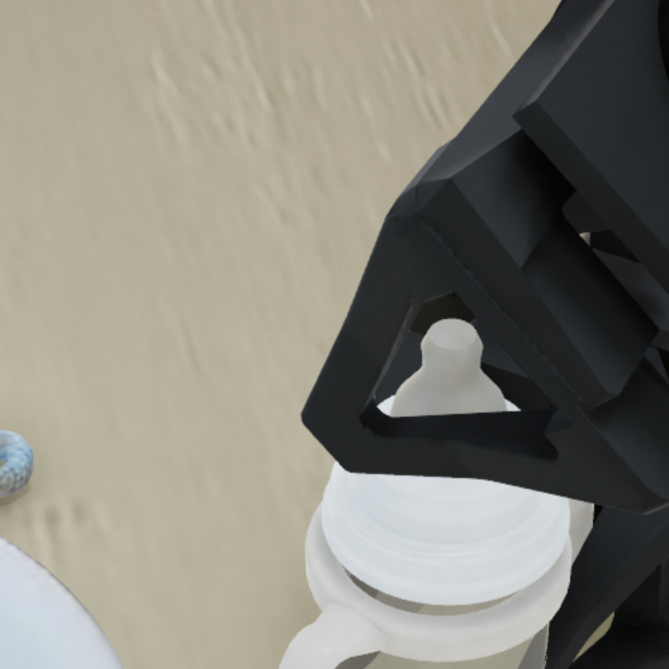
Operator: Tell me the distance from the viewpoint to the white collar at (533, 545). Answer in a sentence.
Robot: Along the camera's viewing axis, the white collar at (533, 545) is 63.9 centimeters out.
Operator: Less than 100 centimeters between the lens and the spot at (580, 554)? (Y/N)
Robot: Y
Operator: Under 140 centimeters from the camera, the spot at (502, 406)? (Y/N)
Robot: Y
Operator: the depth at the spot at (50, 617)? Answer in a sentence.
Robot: In this image, the depth of the spot at (50, 617) is roughly 68.4 centimeters.
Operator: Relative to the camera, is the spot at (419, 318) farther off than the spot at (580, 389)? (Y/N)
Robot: Y
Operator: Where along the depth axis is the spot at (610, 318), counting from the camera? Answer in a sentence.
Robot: The spot at (610, 318) lies at roughly 51.0 centimeters from the camera.
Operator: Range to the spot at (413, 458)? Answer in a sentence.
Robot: The distance from the camera to the spot at (413, 458) is 55.6 centimeters.
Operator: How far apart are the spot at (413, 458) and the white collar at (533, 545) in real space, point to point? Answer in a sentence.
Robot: distance from the spot at (413, 458) to the white collar at (533, 545) is roughly 9.0 centimeters
